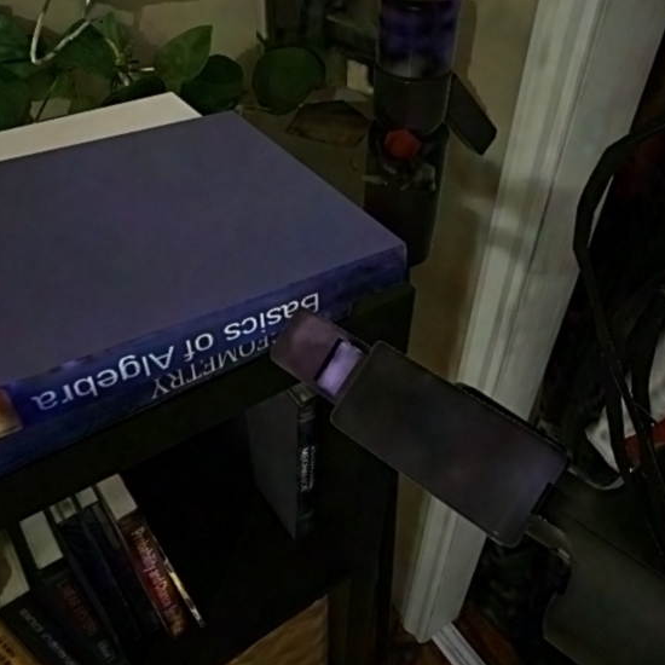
I'm trying to figure out if point [578, 400] or the purple cylinder at [420, 24] is closer to the camera. Which? Answer: purple cylinder at [420, 24]
How far away does the blue book at [84, 247] sit from the point where this was shot? (Unit: centimeters) Answer: 29
Point [634, 38] closer than point [589, 412]? Return a boolean. Answer: True
Compute the depth of point [533, 122] in camera coordinates. (Unit: centimeters) Answer: 72
Check: point [291, 629] nearer than 36 cm to camera? Return a boolean. Answer: False
